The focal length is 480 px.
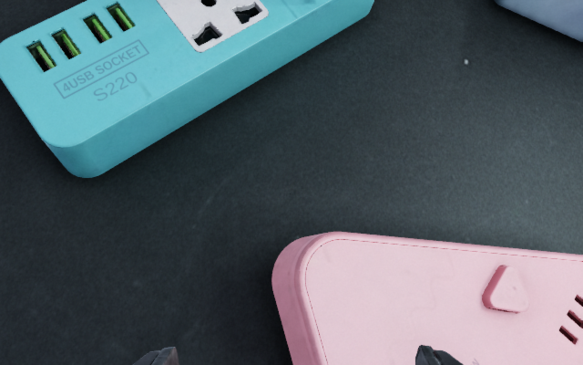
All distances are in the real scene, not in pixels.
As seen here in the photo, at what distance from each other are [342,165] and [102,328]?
11.3 centimetres

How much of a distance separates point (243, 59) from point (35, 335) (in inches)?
4.94

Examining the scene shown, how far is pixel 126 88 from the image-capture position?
0.170m

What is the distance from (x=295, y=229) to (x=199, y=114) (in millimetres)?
63

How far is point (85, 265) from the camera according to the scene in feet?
0.587

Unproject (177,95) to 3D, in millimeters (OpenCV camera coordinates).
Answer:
(-42, -32, 177)

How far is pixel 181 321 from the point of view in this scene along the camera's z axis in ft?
0.582

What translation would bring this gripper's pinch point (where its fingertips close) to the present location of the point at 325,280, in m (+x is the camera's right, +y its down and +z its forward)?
(0.009, -0.010, 0.045)

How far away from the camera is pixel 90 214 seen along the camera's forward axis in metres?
0.185

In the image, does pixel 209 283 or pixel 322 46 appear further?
pixel 322 46

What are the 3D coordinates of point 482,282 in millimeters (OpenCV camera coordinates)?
(61, 32, 154)

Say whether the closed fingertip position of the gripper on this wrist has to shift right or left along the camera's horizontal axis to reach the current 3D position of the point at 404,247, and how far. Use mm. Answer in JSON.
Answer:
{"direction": "right", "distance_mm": 34}

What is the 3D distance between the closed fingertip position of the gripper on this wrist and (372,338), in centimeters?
5.1

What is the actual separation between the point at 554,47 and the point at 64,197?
0.785ft

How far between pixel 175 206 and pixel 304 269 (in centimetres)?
7.4

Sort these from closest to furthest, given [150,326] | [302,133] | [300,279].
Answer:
[300,279]
[150,326]
[302,133]

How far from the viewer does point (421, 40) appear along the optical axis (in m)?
0.233

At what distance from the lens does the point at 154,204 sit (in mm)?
190

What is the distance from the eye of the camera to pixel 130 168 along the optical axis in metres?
0.193

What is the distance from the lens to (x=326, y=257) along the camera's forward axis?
141 mm

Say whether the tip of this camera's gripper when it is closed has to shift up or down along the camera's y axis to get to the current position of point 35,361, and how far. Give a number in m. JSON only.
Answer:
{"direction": "down", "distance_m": 0.023}

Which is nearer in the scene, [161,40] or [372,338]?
[372,338]

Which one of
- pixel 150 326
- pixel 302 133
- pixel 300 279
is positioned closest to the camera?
pixel 300 279

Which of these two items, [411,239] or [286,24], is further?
[286,24]

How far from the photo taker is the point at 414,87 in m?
0.224

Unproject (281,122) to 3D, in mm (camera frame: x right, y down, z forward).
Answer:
(-4, -26, 209)

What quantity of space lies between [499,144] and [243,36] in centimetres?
12.5
